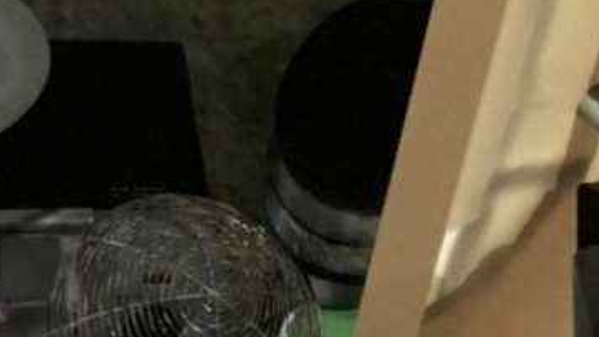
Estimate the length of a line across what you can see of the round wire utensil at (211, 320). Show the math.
Real size ≈ 15.2 cm
Edges: (45, 320), (322, 320)
Size in pixels = 322 − 45 = 277 px
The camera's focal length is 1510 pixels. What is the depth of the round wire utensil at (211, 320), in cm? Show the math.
Depth = focal length × real size / size in pixels = 1510 × 15.2 / 277 = 82.9 cm
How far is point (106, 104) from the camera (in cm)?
103.5
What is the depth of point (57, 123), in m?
1.010
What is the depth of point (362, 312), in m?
0.340
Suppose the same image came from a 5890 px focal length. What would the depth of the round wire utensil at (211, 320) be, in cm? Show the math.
Depth = focal length × real size / size in pixels = 5890 × 15.2 / 277 = 323.2 cm
